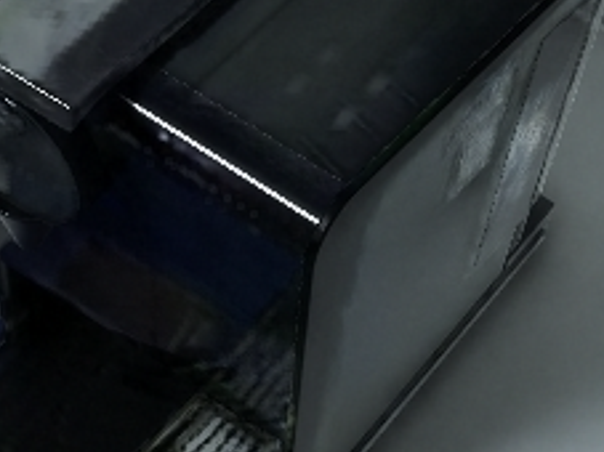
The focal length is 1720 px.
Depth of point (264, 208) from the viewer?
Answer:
58.9 cm
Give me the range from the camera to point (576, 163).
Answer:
92.0 cm
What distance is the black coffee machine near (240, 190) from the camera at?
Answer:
59.2 cm
